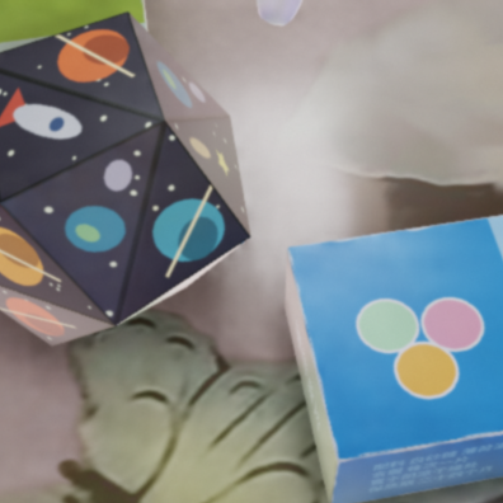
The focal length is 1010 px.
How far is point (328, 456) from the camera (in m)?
0.200
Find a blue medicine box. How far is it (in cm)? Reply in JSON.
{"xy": [452, 319], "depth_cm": 20.7}
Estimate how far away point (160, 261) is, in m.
0.200
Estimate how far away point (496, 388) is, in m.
0.199
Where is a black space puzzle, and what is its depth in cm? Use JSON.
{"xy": [89, 236], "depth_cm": 19.2}
